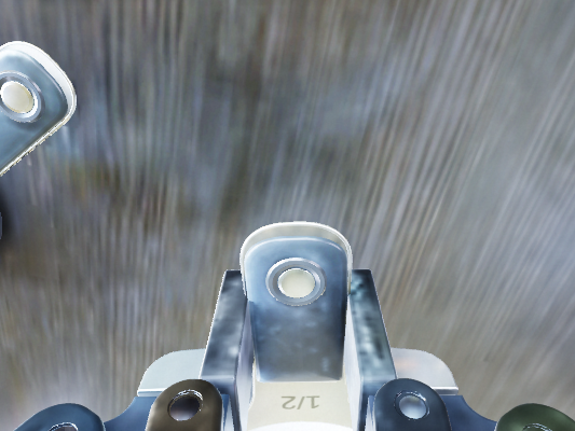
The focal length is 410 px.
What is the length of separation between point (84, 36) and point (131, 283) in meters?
0.101

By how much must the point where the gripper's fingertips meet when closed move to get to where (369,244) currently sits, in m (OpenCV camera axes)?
(0.031, -0.011, 0.056)

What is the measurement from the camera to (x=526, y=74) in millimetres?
135

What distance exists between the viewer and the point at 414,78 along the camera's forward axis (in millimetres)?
138

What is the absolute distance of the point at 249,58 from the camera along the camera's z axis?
13.7cm

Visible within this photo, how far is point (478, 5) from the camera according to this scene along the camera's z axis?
0.127 m

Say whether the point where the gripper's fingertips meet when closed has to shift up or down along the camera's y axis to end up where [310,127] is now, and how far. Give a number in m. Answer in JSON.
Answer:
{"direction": "up", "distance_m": 0.055}

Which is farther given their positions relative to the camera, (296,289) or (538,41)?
(538,41)

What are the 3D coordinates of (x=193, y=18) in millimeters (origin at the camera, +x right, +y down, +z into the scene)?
(-30, -63, 132)

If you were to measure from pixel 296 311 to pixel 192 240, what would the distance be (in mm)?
86

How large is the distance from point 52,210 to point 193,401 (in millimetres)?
130

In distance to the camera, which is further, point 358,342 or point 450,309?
point 450,309

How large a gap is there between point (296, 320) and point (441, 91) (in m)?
0.095

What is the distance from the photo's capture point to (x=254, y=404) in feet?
0.388

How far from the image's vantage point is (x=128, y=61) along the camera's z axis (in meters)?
0.139

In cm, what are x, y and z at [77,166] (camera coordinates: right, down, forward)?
(-8.0, -1.9, 15.8)

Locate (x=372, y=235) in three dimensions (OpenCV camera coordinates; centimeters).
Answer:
(3.5, 0.8, 16.7)

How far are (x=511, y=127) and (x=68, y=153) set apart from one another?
0.163m

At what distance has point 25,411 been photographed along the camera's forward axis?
22.6 centimetres

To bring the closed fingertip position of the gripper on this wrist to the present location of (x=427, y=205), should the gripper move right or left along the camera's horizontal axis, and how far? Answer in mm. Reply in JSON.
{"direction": "right", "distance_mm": 52}

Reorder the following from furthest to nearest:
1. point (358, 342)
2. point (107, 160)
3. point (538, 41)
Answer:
point (107, 160) → point (538, 41) → point (358, 342)

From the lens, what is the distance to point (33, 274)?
0.599 feet

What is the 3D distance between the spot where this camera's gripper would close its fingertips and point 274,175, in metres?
0.058

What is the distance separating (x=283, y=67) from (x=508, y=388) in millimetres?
192

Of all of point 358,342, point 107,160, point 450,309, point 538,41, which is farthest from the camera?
point 450,309

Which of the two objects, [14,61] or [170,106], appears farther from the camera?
[170,106]

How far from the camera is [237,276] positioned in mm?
105
